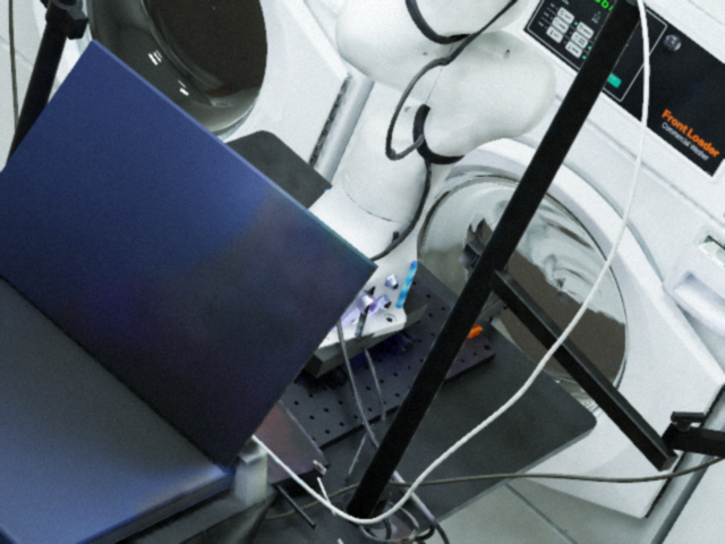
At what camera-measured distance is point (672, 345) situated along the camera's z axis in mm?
3105

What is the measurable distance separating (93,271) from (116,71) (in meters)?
0.206

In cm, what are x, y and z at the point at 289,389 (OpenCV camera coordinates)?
(-8.3, 13.4, 269.6)

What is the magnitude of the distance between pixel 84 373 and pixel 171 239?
16.4 cm

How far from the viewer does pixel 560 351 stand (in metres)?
2.308

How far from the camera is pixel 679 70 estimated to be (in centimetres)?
304.4

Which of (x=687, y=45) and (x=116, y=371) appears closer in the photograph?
(x=116, y=371)

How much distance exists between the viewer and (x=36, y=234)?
2469 millimetres

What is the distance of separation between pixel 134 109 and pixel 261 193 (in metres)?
0.169

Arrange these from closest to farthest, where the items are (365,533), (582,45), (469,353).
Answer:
(365,533)
(469,353)
(582,45)

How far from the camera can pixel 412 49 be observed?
8.344 ft

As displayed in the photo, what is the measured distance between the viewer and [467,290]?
2.379 metres

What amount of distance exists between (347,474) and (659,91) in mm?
752

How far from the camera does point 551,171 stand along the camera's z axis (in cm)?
227.2

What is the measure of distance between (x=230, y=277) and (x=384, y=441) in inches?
10.69

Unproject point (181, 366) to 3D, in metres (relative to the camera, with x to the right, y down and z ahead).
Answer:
(-0.183, 0.096, 2.400)

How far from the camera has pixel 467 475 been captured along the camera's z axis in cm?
271.1

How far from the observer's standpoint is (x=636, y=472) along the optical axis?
321.4cm

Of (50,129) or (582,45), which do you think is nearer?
(50,129)

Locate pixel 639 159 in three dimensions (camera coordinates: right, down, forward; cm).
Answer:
(24.7, -10.0, 211.0)

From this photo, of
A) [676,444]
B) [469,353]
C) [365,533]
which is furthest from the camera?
[469,353]

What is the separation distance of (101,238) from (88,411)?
0.605ft
